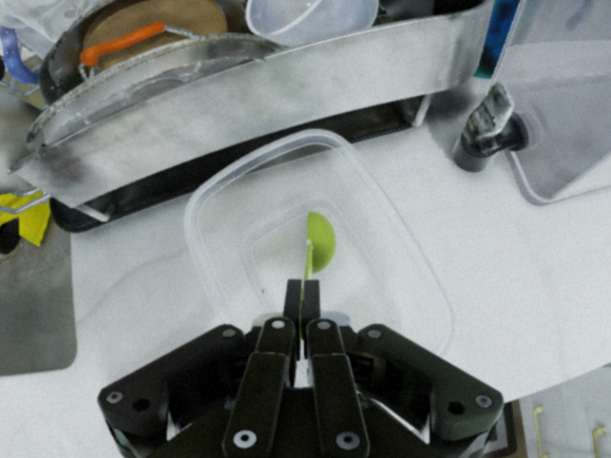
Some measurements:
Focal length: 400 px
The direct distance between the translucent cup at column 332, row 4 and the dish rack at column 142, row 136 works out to one hundred nineteen millimetres.
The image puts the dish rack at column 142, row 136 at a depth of one hundred ninety-nine millimetres.
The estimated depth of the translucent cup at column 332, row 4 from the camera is one hundred fifty-three millimetres.
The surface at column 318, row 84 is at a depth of two hundred two millimetres.
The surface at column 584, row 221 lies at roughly two hundred sixty-two millimetres from the camera.
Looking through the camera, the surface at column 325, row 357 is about one hundred eighteen millimetres away.
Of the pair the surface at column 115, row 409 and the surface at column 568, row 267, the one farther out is the surface at column 568, row 267.
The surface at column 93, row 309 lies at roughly two hundred eighty-three millimetres from the camera.
